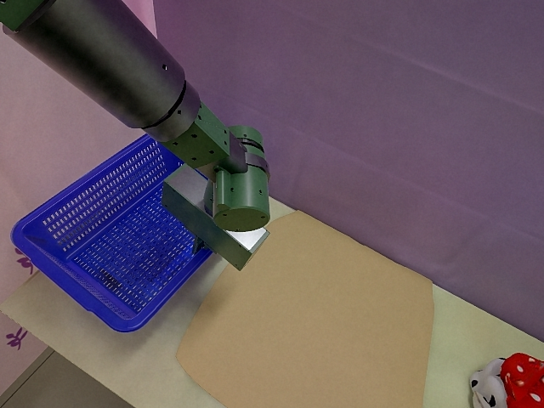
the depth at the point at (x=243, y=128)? Around 373mm.
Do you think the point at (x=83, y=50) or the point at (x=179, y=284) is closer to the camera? The point at (x=83, y=50).
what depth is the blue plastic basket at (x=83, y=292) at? Around 524mm.
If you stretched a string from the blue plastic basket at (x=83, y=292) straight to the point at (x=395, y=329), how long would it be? Around 548mm.
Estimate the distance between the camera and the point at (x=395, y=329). Around 716mm.
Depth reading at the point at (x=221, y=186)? Around 328mm.
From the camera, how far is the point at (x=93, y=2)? Around 199mm.
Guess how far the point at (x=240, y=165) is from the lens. Around 337mm.
